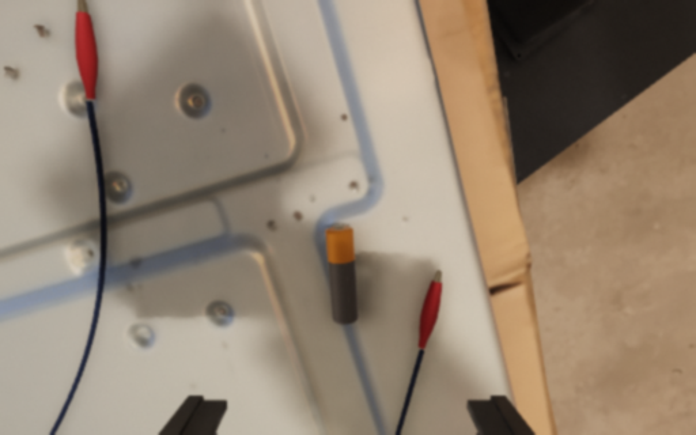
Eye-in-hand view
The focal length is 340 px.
the red alligator clip at column 83, row 34 forward distance from tips along the tool axis ... 6 centimetres
lateral gap from the gripper to the red alligator clip at column 83, row 34 ... 12 centimetres left
fingertip distance (the spot at pixel column 84, row 350) ... 16 centimetres
the spot at pixel column 322, row 98 left/right of gripper ... left
fingertip offset to the spot at pixel column 367, row 311 ... 1 centimetre right, then 0 centimetres up, then 7 centimetres forward
fingertip plane to the spot at pixel column 322, row 98 ... 7 centimetres
wrist-cam vertical offset from the tool axis to the spot at pixel column 322, row 98 ... 11 centimetres up
